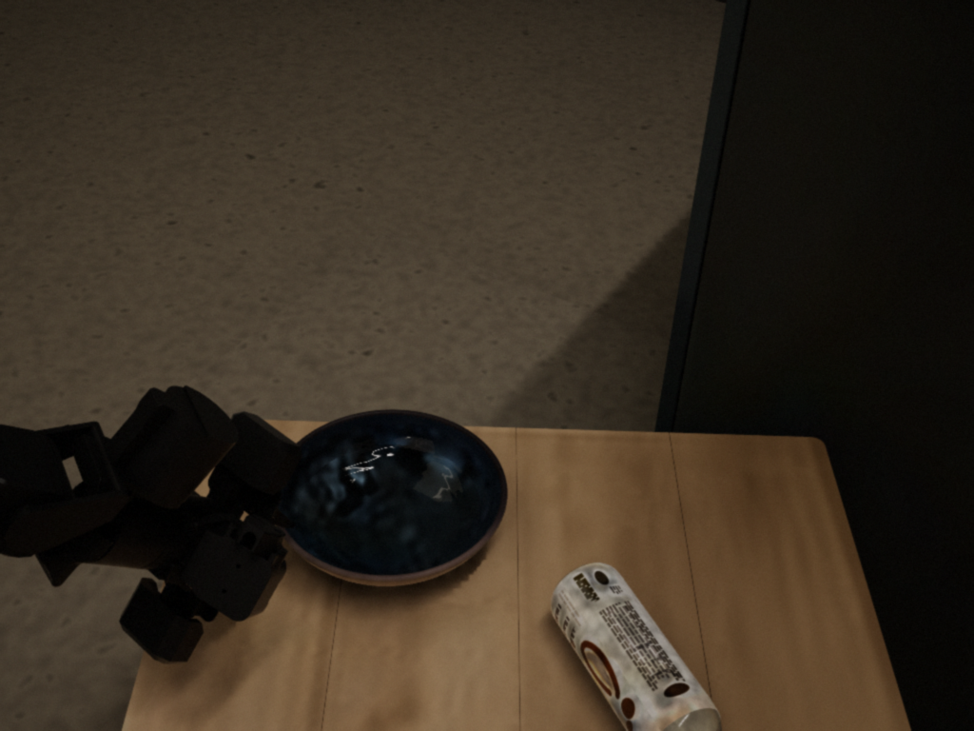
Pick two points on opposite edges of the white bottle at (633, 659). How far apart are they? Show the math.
Real size ≈ 6.4 cm
Endpoints: (597, 686), (665, 636)
Size in pixels = √((665 - 597)² + (686 - 636)²) = 84 px
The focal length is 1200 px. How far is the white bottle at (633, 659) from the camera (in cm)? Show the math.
Depth = focal length · real size / size in pixels = 1200 · 6.4 / 84 = 91.4 cm
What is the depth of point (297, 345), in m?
1.985
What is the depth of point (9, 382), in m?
1.889
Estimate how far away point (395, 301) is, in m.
2.088
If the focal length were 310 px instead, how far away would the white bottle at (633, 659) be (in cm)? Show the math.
Depth = focal length · real size / size in pixels = 310 · 6.4 / 84 = 23.6 cm
